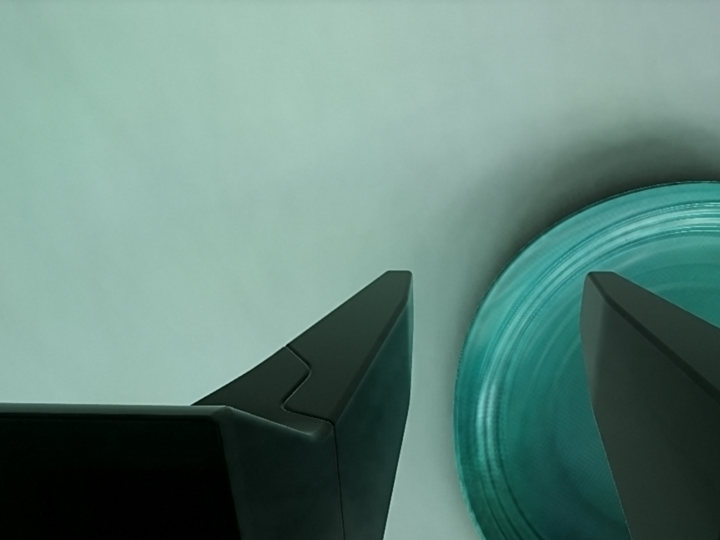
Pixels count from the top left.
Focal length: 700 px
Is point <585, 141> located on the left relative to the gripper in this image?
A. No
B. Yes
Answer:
A
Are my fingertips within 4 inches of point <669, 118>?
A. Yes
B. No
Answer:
B
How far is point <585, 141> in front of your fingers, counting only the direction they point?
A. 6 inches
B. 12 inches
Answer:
A
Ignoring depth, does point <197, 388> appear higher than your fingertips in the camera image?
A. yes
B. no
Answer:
B
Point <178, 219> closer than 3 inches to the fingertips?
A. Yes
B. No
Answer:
B
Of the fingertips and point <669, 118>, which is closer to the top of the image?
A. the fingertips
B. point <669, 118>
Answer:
B
